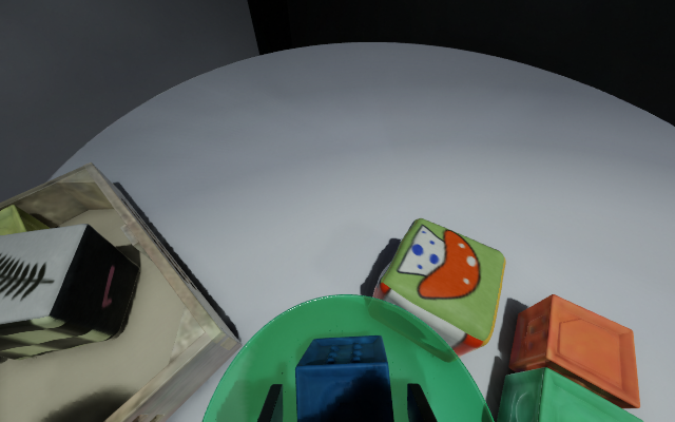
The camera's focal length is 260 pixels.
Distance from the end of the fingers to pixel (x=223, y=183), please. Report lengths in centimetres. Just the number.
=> 29.9
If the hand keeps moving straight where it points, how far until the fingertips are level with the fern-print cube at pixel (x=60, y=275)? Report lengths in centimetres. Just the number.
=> 2.5
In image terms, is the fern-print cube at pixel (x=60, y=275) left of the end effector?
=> yes
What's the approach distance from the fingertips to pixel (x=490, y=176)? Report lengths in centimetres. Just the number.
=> 20.1
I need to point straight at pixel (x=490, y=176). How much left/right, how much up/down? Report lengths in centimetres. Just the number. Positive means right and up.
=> (21.3, 16.6)
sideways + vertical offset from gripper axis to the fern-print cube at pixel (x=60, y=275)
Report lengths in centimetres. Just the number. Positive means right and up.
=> (-20.5, 6.4)
